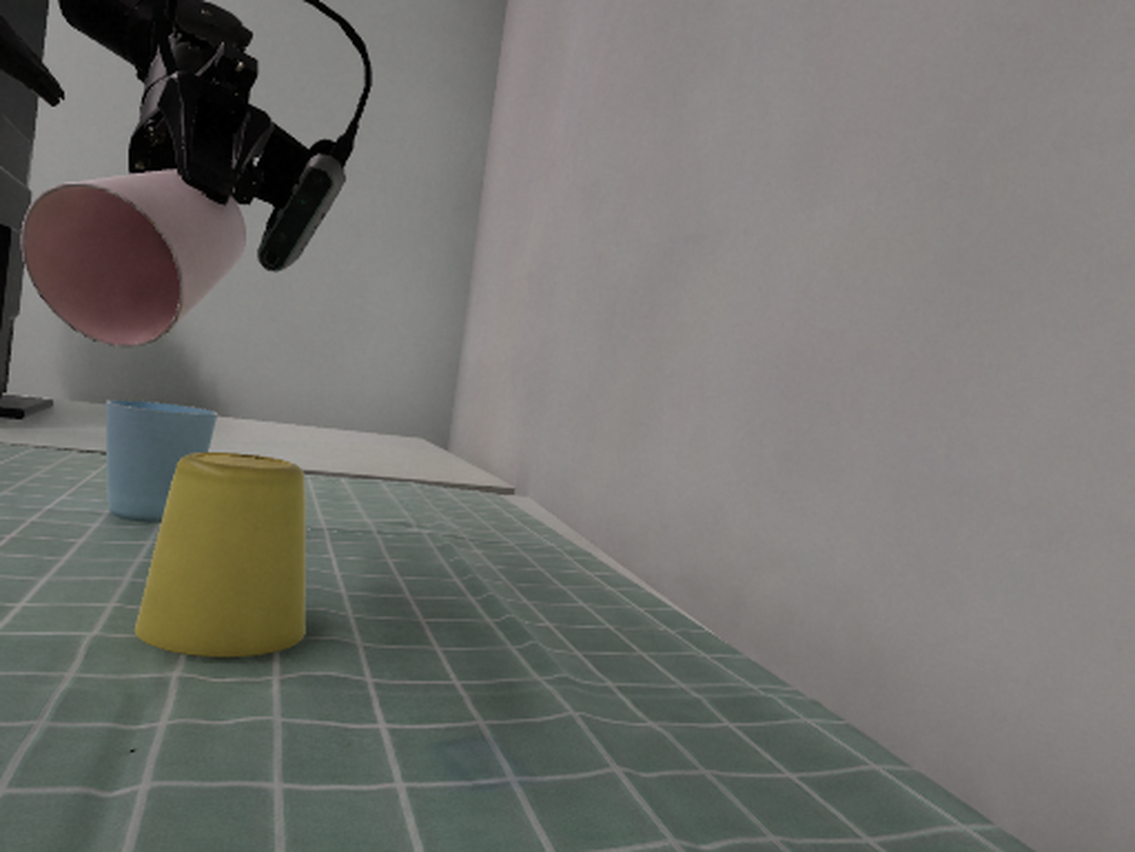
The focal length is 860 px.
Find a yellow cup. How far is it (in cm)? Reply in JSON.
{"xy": [216, 513], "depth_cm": 37.7}
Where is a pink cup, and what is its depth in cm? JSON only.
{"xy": [134, 242], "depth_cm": 44.5}
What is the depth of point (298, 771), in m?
0.286
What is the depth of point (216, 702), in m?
0.331
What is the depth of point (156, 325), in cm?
41.3
